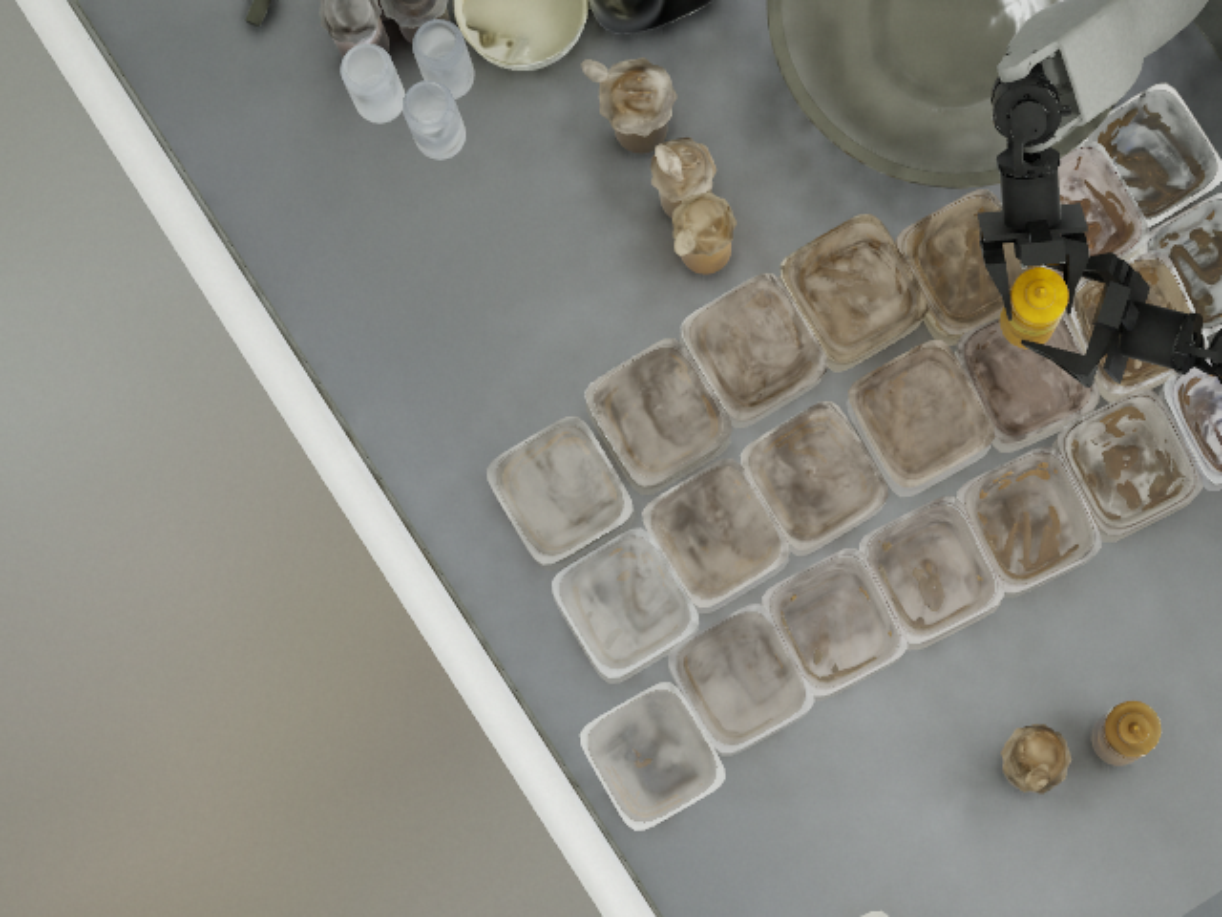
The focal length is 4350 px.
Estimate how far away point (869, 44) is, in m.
4.649
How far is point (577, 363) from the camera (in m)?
4.622
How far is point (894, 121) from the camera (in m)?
4.622
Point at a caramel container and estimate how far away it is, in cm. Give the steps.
Location: (1146, 455)
Endpoints: (1102, 407), (1157, 517)
Apparent size = √((1157 - 1102)² + (517 - 407)²) = 123 px
Real size ≈ 12.6 cm
Distance = focal length × real size / apparent size = 4350 × 12.6 / 123 = 445.6 cm
